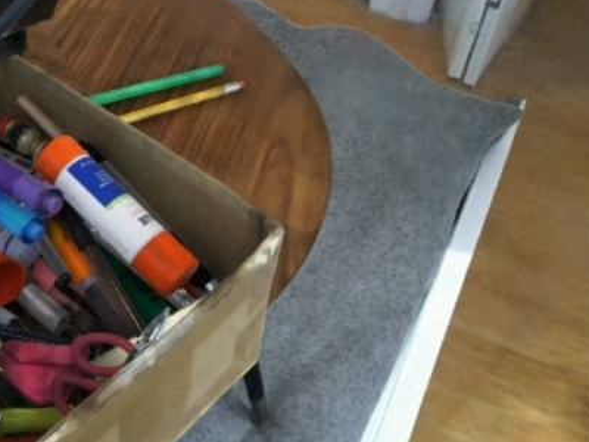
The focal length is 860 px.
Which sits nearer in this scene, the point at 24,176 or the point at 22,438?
the point at 22,438

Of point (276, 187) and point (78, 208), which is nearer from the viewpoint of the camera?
point (78, 208)

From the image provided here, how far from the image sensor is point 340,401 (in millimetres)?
1081

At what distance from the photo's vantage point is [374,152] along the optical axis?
1417mm

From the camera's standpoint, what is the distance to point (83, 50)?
0.694 meters

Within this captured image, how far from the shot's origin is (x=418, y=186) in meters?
1.379

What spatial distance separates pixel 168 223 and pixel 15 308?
10.1 cm

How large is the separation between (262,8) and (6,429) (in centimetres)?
131.2

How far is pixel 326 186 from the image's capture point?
2.041 feet

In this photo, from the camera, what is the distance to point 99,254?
0.457 meters

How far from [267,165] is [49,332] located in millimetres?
228

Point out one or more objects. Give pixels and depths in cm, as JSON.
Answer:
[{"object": "glue stick", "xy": [87, 179], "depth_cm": 44.9}]

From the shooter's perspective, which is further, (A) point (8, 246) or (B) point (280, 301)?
(B) point (280, 301)

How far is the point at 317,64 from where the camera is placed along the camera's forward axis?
1.538 meters

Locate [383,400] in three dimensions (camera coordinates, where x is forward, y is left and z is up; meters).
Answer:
(1.405, -0.142, -0.288)

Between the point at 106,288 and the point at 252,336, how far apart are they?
0.278 feet

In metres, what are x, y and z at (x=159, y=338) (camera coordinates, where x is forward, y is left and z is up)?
(0.373, 0.059, -0.051)

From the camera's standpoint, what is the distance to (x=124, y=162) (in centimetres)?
48.9
